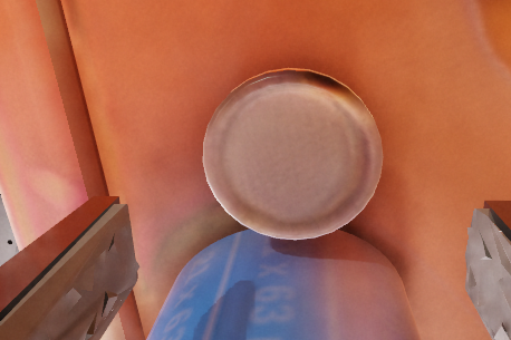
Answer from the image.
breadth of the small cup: 4.0 centimetres
